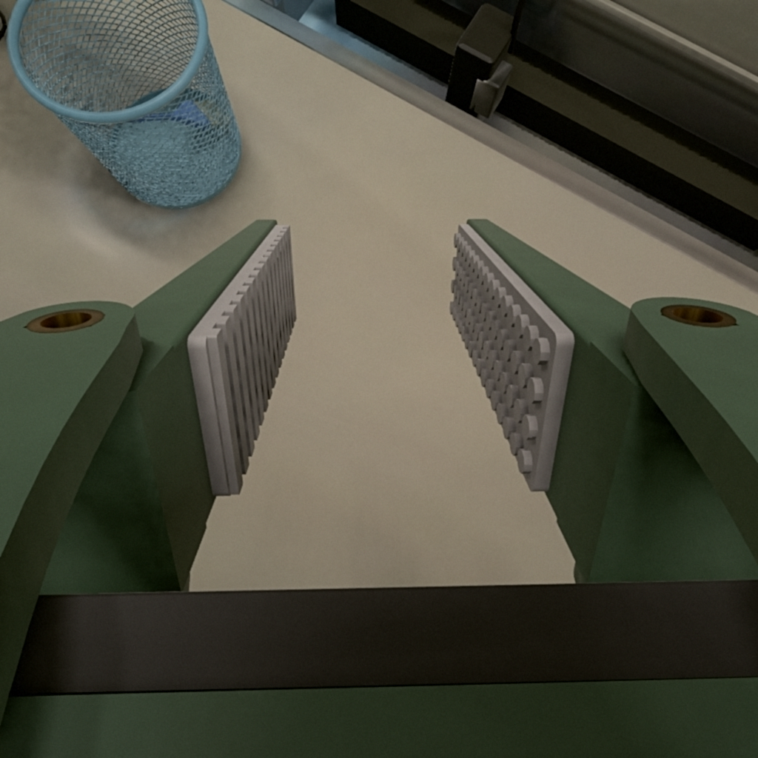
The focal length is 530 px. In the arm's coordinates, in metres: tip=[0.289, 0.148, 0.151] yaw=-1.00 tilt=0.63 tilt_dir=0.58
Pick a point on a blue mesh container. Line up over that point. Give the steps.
Blue mesh container: at (151, 161)
Going straight down, the gripper lands at: (369, 395)
Gap right in the picture ≈ -0.112 m
Gap up in the picture ≈ 0.116 m
Picture right, in the arm's axes = (cos(yaw), sin(yaw)) = (cos(-1.00), sin(-1.00)) = (0.540, -0.841)
Picture up, in the arm's axes = (-sin(yaw), cos(yaw)) = (0.841, 0.540)
Move = gap right · picture right + gap up · picture up = -0.112 · (0.540, -0.841) + 0.116 · (0.841, 0.540) = (0.037, 0.157) m
Target = tip + move = (0.289, 0.148) + (0.037, 0.157) = (0.326, 0.305) m
Distance to move = √(0.037² + 0.157²) = 0.161 m
Lined up already (within 0.02 m)? 0.161 ≥ 0.02, so no
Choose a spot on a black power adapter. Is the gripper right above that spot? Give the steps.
Black power adapter: at (475, 70)
Going straight down, the gripper lands at: (369, 395)
Gap right in the picture ≈ 0.076 m
Gap up in the picture ≈ 0.226 m
Picture right, in the arm's axes = (cos(yaw), sin(yaw)) = (cos(-1.00), sin(-1.00)) = (0.540, -0.841)
Picture up, in the arm's axes = (-sin(yaw), cos(yaw)) = (0.841, 0.540)
Move = gap right · picture right + gap up · picture up = 0.076 · (0.540, -0.841) + 0.226 · (0.841, 0.540) = (0.231, 0.058) m
Target = tip + move = (0.289, 0.148) + (0.231, 0.058) = (0.520, 0.206) m
Distance to move = √(0.231² + 0.058²) = 0.238 m
Lined up (within 0.02 m)? 0.238 ≥ 0.02, so no
